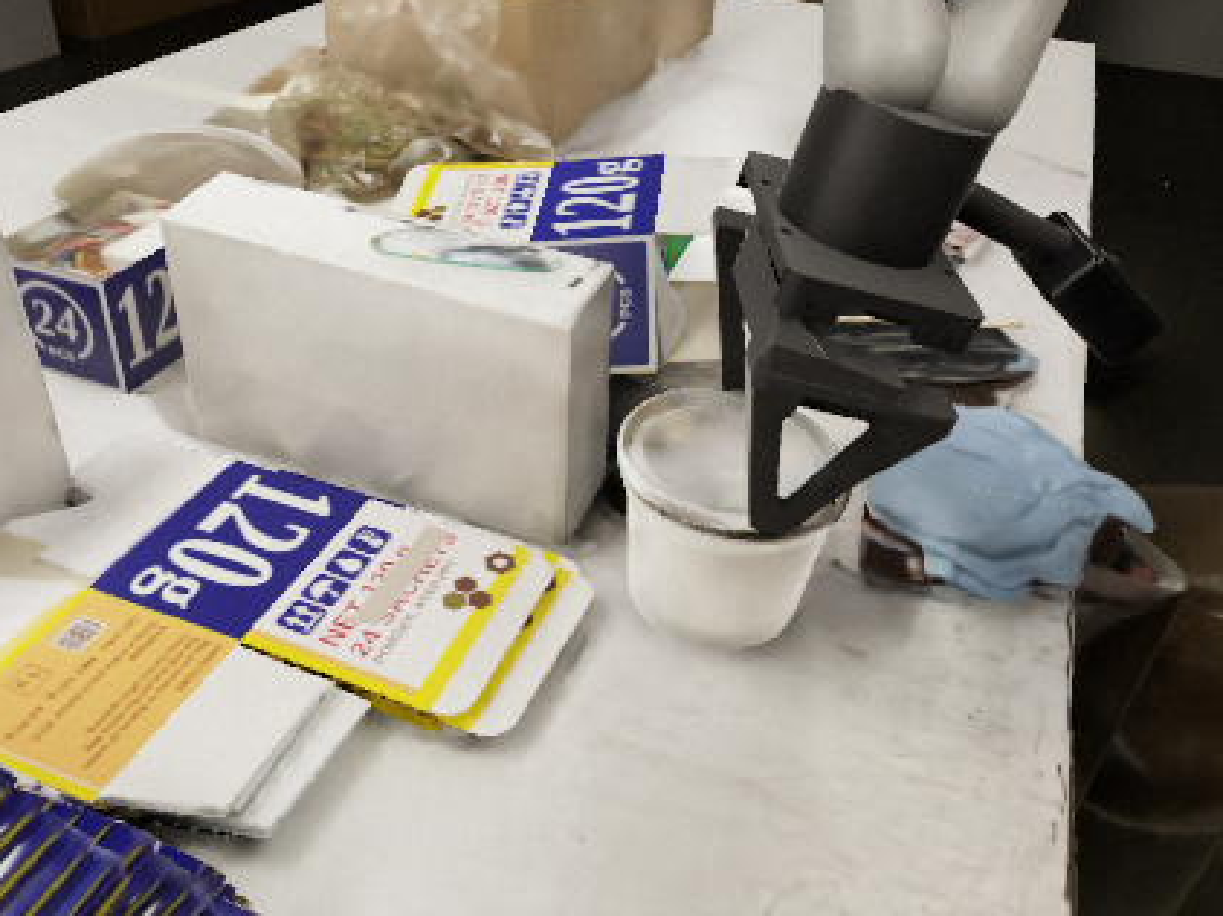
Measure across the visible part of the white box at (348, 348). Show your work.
Actual size ≈ 21.0 cm
Edges: (174, 307), (608, 410)
Apparent size = √((608 - 174)² + (410 - 307)²) = 446 px
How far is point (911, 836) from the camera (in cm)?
37.7
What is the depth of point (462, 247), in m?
0.456
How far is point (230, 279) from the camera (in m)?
0.482
